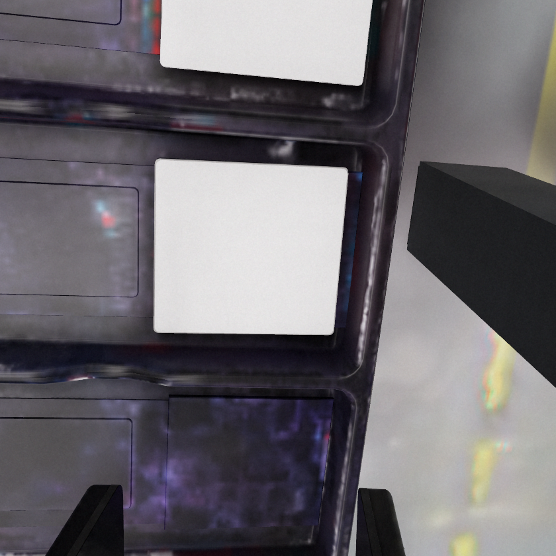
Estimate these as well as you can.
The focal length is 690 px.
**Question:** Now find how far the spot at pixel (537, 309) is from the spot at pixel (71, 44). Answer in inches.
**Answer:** roughly 21.6 in

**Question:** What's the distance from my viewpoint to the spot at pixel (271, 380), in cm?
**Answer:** roughly 17.8 cm

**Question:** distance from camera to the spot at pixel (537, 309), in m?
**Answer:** roughly 0.624 m

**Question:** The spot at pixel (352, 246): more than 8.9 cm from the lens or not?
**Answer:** yes

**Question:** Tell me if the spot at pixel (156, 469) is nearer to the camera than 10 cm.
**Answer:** no

